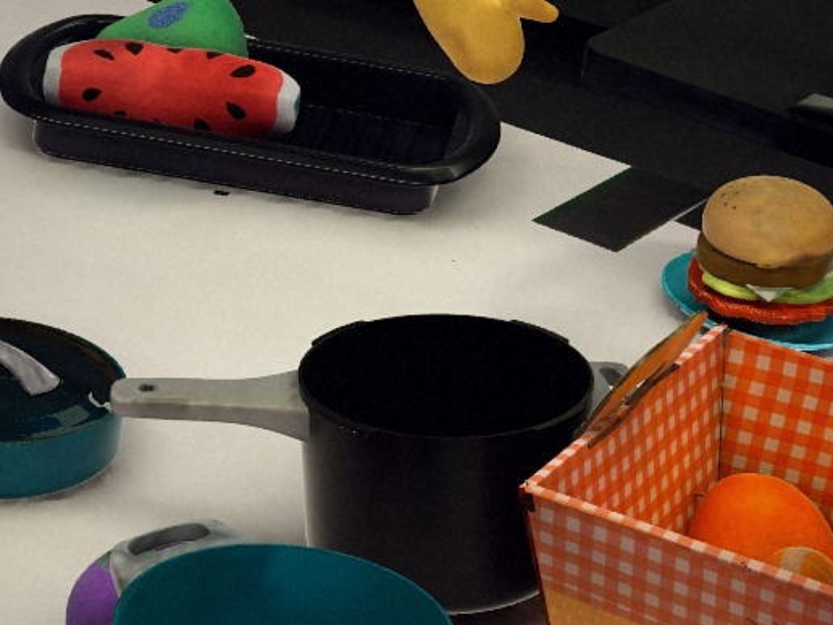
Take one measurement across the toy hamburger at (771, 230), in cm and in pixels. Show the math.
True span ≈ 7.3 cm
Opposite edges: (771, 176), (771, 324)
Span in pixels = 324 − 176 = 148 px
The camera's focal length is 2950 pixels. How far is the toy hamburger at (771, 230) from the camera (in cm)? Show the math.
Depth = focal length × true span ÷ span in pixels = 2950 × 7.3 ÷ 148 = 145.5 cm
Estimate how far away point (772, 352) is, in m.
1.172
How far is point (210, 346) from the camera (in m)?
1.324
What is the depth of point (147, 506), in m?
1.188
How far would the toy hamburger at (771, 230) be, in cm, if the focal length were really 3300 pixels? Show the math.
Depth = focal length × true span ÷ span in pixels = 3300 × 7.3 ÷ 148 = 162.8 cm
